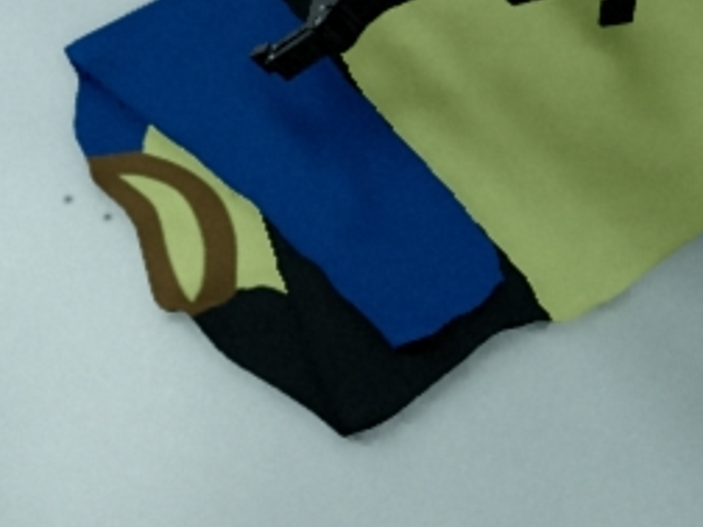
farther from camera: point (x=271, y=121) or point (x=87, y=467)? Point (x=271, y=121)
Need depth of point (x=592, y=249) from the camera. Roughly is fine. About 0.66 m
Does the gap between the lens and point (x=216, y=288) exceed 1.3 m? No
Compute the depth of point (x=285, y=160) in camera coordinates. Roughly is fine. About 0.65 m
distance from point (x=271, y=121) to point (x=592, y=249)? Roughly is fine. About 0.22 m
